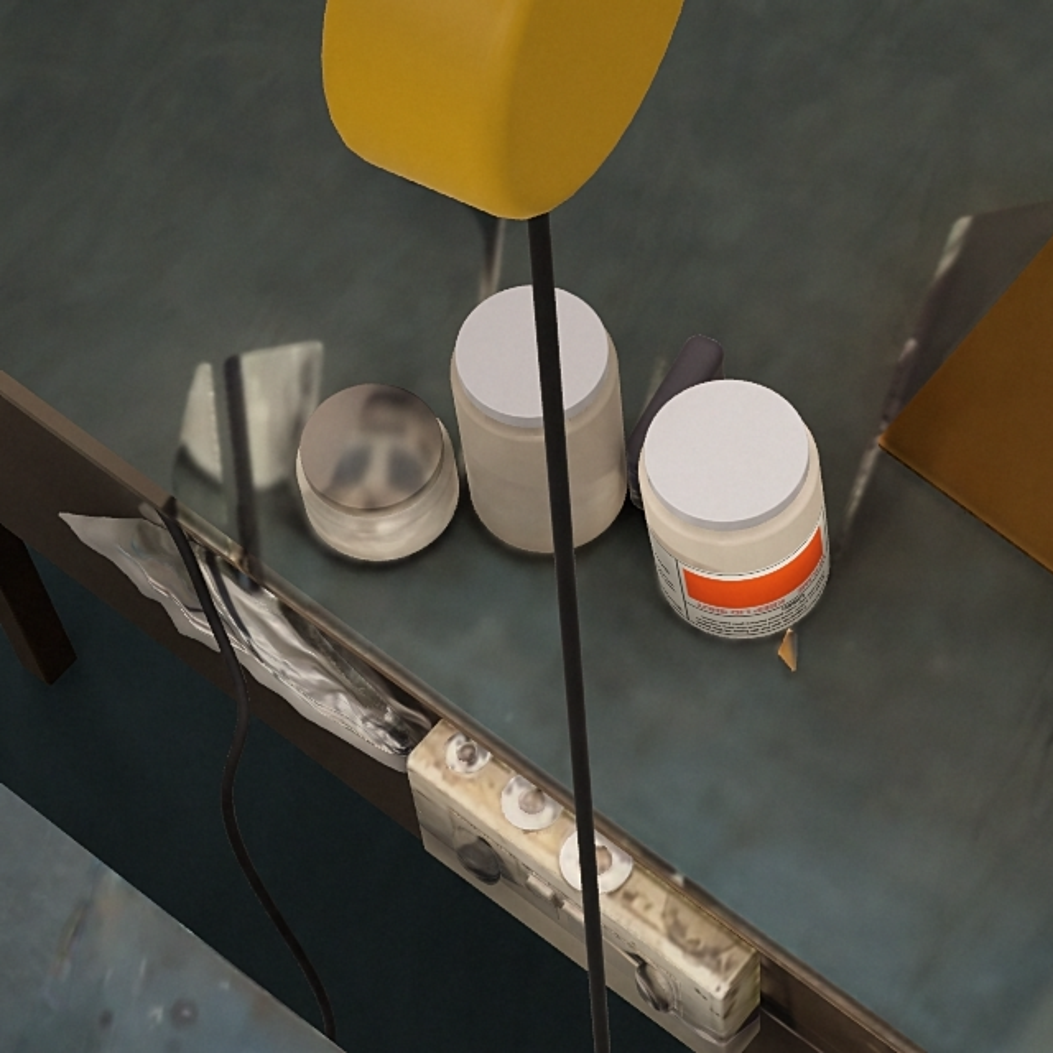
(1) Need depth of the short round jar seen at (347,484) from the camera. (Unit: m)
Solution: approx. 1.7 metres
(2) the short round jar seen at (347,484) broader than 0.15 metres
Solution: no
